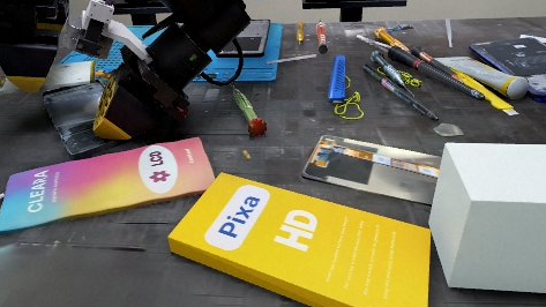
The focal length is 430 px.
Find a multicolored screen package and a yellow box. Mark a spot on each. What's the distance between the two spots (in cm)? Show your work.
Multicolored screen package: pixel (182, 174), depth ≈ 39.1 cm
Yellow box: pixel (321, 248), depth ≈ 29.7 cm
Gap in the image plane ≈ 11.9 cm
Depth gap = 39.1 - 29.7 = 9.4 cm
Total distance = sqrt(gap in the image plane^2 + depth gap^2) = sqrt(11.9^2 + 9.4^2) = 15.2 cm
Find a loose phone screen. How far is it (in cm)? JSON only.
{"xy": [338, 159], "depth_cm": 40.7}
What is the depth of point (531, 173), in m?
0.262
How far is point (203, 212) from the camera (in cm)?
33.4
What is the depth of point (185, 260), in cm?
31.5
